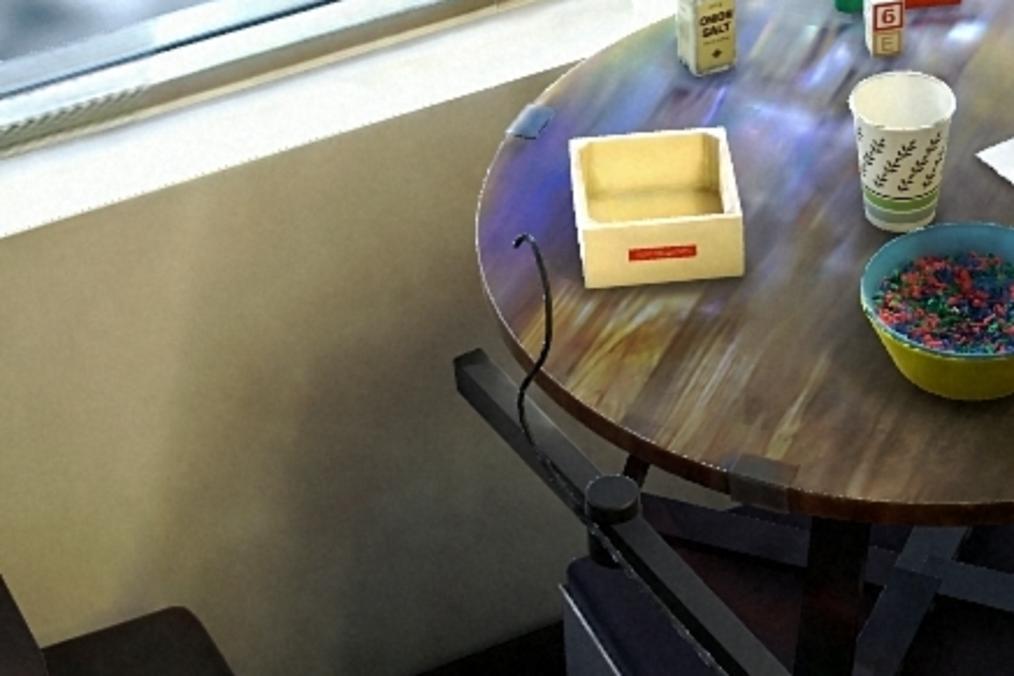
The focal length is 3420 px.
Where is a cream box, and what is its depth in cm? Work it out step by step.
Location: (639, 212)
Edge pixels: (575, 214), (739, 200)
Apparent size = √((739 - 575)² + (214 - 200)²) = 165 px
Actual size ≈ 13.5 cm
Distance = focal length × actual size / apparent size = 3420 × 13.5 / 165 = 279.8 cm
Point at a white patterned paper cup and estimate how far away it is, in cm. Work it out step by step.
Location: (913, 114)
Edge pixels: (902, 72), (902, 231)
Apparent size = 231 - 72 = 159 px
Actual size ≈ 13.3 cm
Distance = focal length × actual size / apparent size = 3420 × 13.3 / 159 = 286.1 cm
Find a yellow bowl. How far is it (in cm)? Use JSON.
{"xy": [915, 361], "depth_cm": 264.6}
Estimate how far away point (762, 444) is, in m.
2.644
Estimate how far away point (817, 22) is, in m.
3.132
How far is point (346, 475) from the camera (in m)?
3.612
